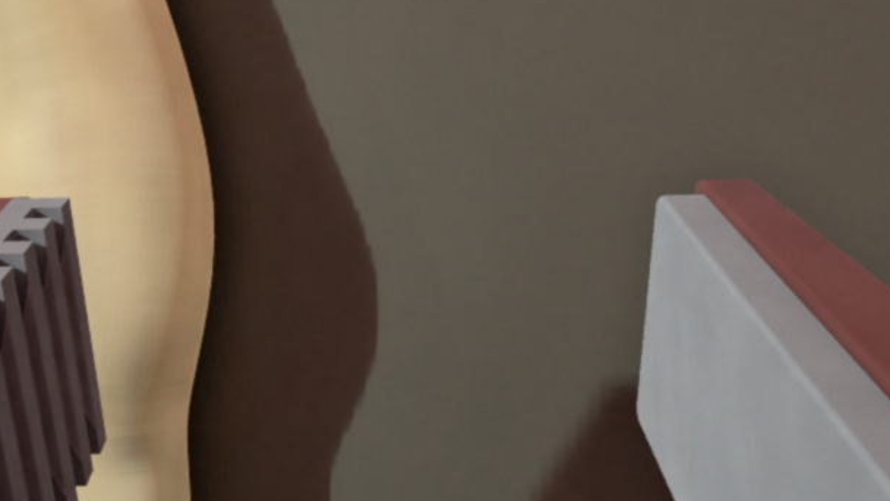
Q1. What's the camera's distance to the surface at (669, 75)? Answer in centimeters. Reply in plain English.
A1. Measured from the camera, the surface at (669, 75) is 11.8 cm away.

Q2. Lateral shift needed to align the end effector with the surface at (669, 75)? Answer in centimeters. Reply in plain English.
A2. The side offset from the fingertips to the surface at (669, 75) works out to 3.6 cm to the right.

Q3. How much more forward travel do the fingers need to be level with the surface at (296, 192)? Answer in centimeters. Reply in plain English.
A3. The approach-axis offset between the TCP and the surface at (296, 192) is 4.8 cm.

